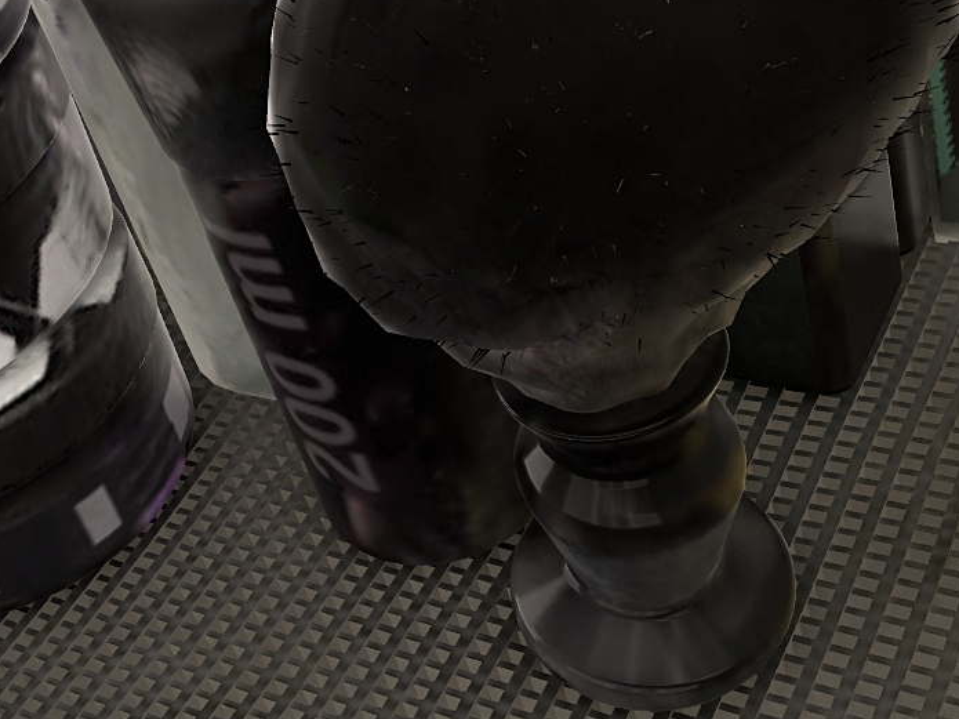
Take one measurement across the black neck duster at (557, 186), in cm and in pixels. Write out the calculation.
Actual size ≈ 6.8 cm
Edge pixels: (258, 95), (785, 256)
Size in the image = √((785 − 258)² + (256 − 95)²) = 551 px
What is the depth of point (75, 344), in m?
0.321
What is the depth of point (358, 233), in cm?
19.8
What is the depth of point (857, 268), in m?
0.308
